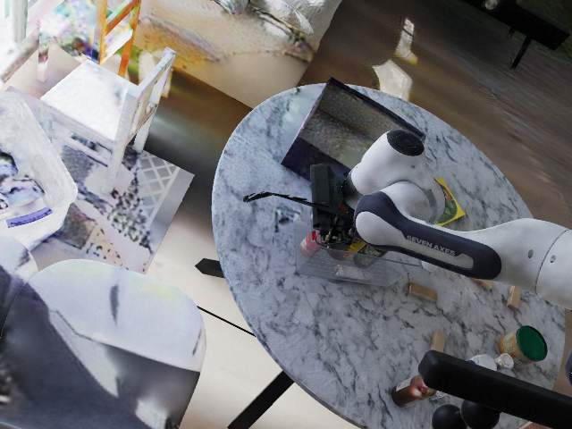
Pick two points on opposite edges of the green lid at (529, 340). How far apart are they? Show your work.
Physical size ≈ 9.0 cm
Endpoints: (518, 329), (545, 357)
Size in the image = √((545 − 518)² + (357 − 329)²) = 39 px
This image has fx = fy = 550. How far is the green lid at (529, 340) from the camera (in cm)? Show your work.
Depth = focal length × physical size ÷ size in the image = 550 × 9.0 ÷ 39 = 126.9 cm
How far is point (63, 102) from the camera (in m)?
1.77
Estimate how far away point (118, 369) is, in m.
1.27
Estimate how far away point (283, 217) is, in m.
1.30
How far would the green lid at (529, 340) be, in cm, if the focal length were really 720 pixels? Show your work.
Depth = focal length × physical size ÷ size in the image = 720 × 9.0 ÷ 39 = 166.2 cm
